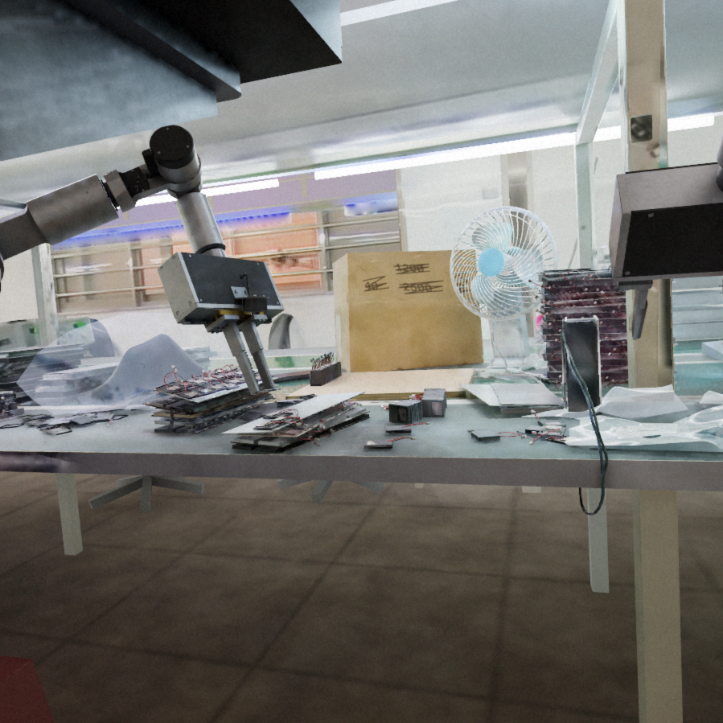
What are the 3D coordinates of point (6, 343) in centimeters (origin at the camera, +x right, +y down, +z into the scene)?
(-139.4, -6.9, 226.8)

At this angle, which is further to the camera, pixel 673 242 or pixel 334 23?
pixel 673 242

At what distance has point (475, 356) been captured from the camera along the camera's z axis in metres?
1.404

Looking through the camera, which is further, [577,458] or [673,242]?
[577,458]

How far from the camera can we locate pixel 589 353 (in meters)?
0.737

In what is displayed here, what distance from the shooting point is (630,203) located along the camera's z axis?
0.419 meters

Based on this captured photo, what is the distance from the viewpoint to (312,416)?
75.2 centimetres

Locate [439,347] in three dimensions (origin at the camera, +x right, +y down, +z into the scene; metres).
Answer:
(0.185, -0.034, 1.389)

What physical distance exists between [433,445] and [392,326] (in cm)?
72.9

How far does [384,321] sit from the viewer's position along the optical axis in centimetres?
135.9

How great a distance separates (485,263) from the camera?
111.8cm

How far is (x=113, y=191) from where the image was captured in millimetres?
728

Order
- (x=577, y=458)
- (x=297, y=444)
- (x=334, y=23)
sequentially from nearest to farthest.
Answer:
(x=334, y=23) < (x=577, y=458) < (x=297, y=444)

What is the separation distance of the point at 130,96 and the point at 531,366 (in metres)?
0.993

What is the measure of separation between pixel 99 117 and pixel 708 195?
0.387m

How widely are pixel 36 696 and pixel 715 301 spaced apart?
1716 mm

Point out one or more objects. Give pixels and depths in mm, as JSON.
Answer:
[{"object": "white fan", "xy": [494, 256], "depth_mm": 1106}]

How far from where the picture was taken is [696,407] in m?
0.761
